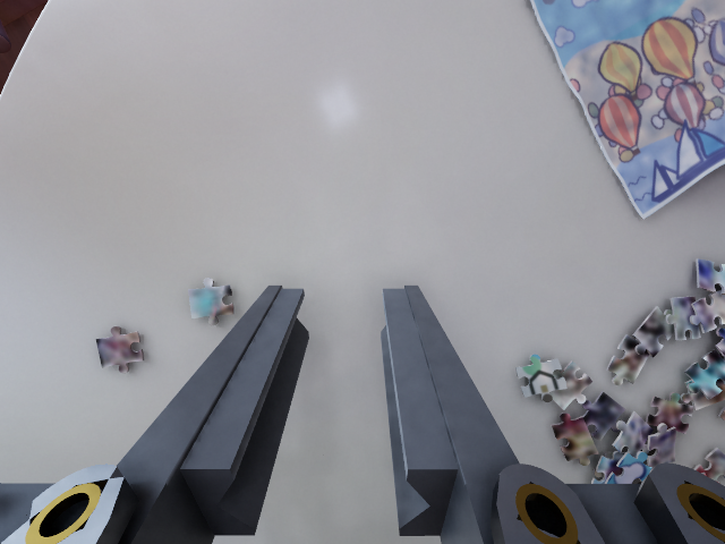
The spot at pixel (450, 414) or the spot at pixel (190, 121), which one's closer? The spot at pixel (450, 414).
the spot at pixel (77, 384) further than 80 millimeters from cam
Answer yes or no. Yes.
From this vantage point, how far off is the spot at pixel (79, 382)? ~130 millimeters.
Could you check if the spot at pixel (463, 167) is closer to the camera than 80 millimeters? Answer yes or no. No.
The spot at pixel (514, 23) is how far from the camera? ~128 millimeters.
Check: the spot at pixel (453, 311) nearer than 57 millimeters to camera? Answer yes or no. No.
